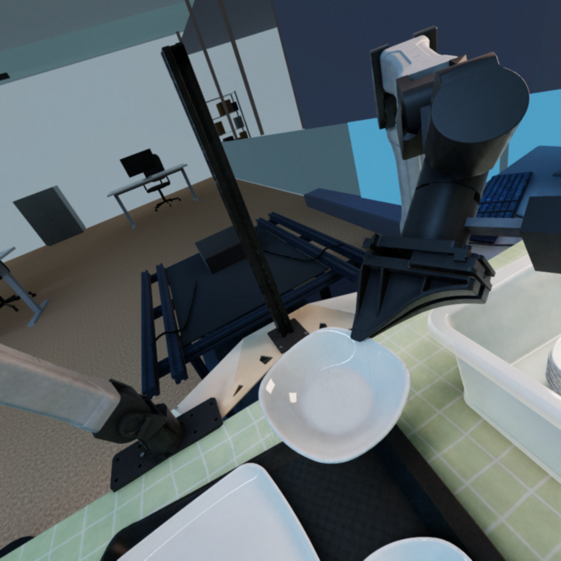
Am I right that the surface at <240, 287> is closer to the camera than the surface at <267, 491>, or not? True or false?
false

Of the two, the surface at <551, 355> and the surface at <385, 381>, which one is farther back?
surface at <551, 355>

The surface at <160, 472> or the surface at <235, 493>: which one is nearer the camera?
surface at <235, 493>

How far into the scene is the surface at <424, 33>, counting from the camera in centimeters? Just the number.
42.5

